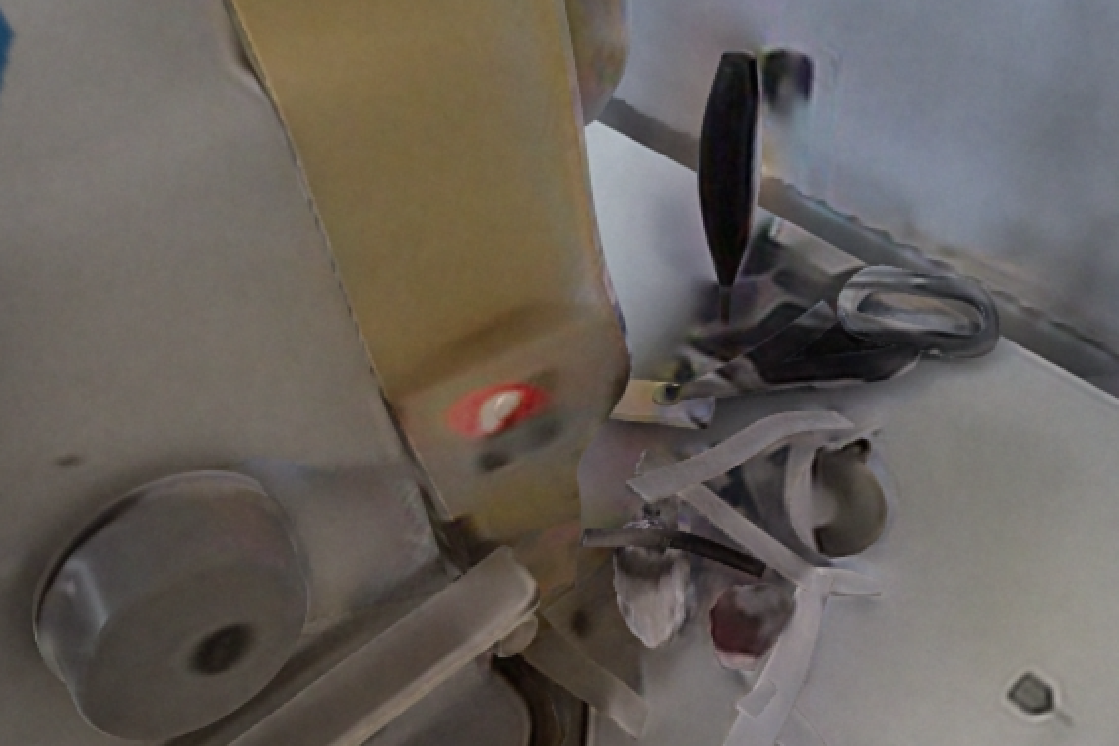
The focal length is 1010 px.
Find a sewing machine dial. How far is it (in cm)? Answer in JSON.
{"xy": [190, 571], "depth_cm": 15.5}
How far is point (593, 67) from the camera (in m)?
0.204
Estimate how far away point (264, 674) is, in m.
0.177
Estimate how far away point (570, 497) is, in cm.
24.9
